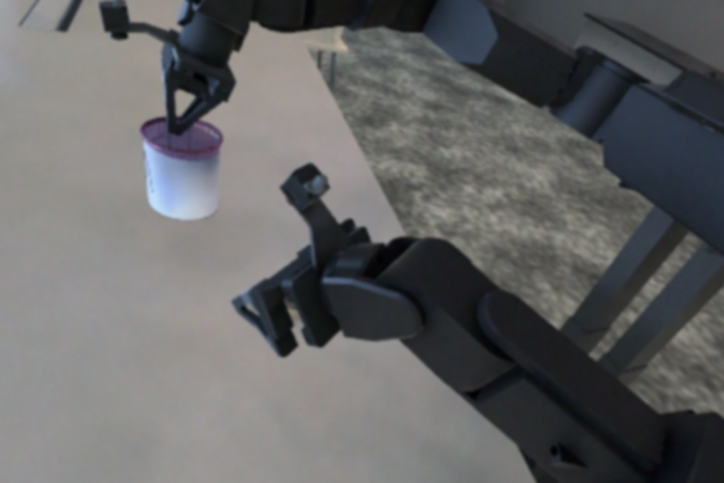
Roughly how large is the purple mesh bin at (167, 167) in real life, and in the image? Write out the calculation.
True size: about 11.1 cm
Opposite edges: (175, 218), (181, 133)
Size in the image = sqrt((181 - 175)^2 + (218 - 133)^2) = 85 px
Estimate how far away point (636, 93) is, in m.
0.641
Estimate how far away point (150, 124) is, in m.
0.560
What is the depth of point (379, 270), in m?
0.368
